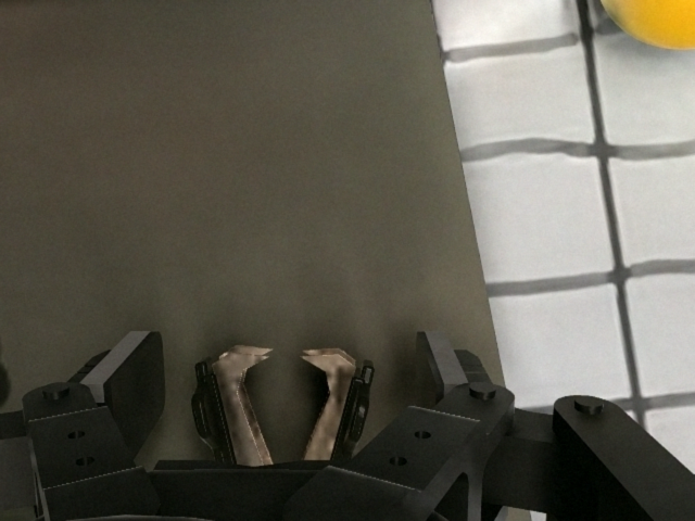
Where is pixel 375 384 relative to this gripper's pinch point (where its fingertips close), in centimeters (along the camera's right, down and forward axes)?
(2.2, 0.6, 1.3)

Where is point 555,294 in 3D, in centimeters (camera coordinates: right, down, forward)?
(6.2, 1.0, 20.7)

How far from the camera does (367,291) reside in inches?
7.65

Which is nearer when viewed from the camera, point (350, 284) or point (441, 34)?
point (350, 284)

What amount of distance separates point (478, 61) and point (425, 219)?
0.057 meters

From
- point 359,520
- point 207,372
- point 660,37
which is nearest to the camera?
point 359,520

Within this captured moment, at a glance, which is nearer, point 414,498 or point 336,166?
point 414,498

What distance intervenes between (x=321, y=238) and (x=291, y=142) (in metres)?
0.029

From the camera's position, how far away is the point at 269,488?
0.101 metres

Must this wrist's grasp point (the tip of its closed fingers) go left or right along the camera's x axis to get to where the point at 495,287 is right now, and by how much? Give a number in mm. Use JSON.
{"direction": "right", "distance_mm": 59}

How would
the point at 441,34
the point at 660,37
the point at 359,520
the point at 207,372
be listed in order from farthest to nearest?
the point at 441,34
the point at 660,37
the point at 207,372
the point at 359,520

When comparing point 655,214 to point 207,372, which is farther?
point 655,214

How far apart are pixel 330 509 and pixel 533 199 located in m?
0.150

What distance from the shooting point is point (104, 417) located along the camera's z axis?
111 mm

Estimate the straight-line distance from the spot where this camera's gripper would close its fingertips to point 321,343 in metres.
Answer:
0.017

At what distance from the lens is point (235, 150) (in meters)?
0.200

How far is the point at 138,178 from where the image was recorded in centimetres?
19.9

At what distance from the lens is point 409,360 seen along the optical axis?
19.2cm

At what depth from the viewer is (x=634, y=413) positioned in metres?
0.202

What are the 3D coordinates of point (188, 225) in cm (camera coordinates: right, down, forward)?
(-4.5, -1.0, 19.7)

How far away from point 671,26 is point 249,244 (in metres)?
0.130

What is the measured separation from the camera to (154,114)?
0.202 meters

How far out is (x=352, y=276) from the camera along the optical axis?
0.640 ft

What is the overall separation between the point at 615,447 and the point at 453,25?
14.9 centimetres

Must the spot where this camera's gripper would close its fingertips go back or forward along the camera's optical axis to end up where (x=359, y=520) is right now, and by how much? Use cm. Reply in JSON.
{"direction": "back", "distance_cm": 9.8}

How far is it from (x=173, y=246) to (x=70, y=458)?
10.4cm

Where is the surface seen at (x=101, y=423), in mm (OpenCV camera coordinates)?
(-38, 25, 108)
